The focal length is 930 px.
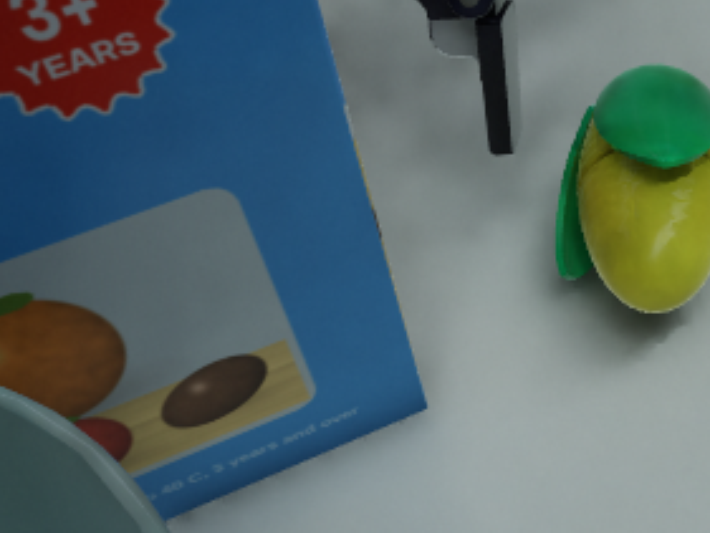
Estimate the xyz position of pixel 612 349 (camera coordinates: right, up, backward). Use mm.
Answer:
(64, -21, -227)

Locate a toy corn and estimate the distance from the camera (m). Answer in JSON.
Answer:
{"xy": [630, 162], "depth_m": 0.217}

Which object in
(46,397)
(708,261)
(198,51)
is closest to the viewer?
(198,51)

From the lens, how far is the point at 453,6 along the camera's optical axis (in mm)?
218

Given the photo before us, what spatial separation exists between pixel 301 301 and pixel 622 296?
7.6 cm

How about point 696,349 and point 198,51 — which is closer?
point 198,51

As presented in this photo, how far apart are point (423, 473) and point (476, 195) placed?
0.308 ft

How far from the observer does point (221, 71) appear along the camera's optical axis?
0.15 m

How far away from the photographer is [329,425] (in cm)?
21.9

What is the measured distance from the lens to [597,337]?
231 mm

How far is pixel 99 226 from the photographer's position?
0.16 m

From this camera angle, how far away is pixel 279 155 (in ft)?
0.54

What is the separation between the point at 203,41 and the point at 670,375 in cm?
13.7

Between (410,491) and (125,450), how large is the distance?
2.45 inches

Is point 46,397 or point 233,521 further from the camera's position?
point 233,521

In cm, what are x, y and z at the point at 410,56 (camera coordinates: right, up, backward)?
(2.0, 7.6, -33.4)

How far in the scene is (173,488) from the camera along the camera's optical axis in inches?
8.52

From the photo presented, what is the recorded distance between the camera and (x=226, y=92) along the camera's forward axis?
154 millimetres
